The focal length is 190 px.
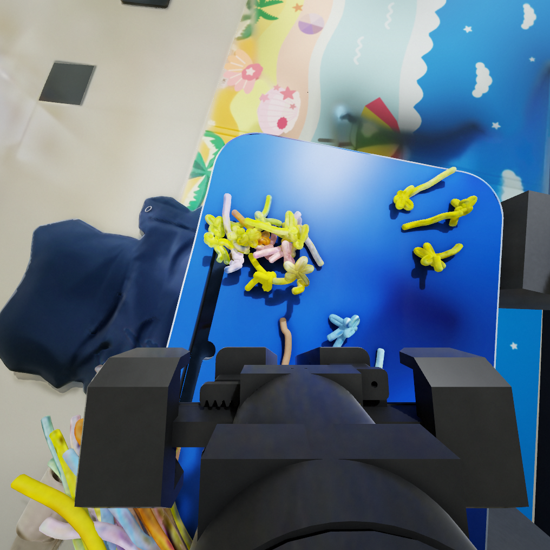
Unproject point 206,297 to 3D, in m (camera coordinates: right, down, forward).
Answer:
(-0.148, 0.050, 0.412)

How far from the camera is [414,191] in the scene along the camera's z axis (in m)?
0.26

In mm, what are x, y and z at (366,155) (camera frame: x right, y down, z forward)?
(128, -167, 269)

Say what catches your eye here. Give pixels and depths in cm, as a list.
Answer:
- straight yellow pipe cleaner [24,488]: 16.1 cm
- yellow flower [291,235]: 21.9 cm
- light blue flower [346,325]: 21.3 cm
- pale pink flower [277,249]: 23.4 cm
- pale pink pipe cleaner [118,537]: 17.3 cm

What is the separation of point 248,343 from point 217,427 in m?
0.20

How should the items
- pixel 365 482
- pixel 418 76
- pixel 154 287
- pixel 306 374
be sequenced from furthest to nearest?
pixel 418 76 > pixel 154 287 > pixel 306 374 > pixel 365 482

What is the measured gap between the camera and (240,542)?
27mm

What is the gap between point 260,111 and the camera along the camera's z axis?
559mm

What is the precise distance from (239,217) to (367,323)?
0.678 feet

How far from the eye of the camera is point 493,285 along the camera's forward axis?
247mm

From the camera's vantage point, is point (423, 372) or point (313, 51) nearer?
point (423, 372)

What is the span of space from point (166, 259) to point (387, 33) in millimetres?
918

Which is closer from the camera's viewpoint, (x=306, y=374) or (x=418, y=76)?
(x=306, y=374)

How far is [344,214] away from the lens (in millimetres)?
257

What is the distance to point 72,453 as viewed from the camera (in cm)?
18.3

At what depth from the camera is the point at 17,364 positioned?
0.43 m

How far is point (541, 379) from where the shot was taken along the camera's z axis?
0.43m

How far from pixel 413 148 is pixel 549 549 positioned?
750 millimetres
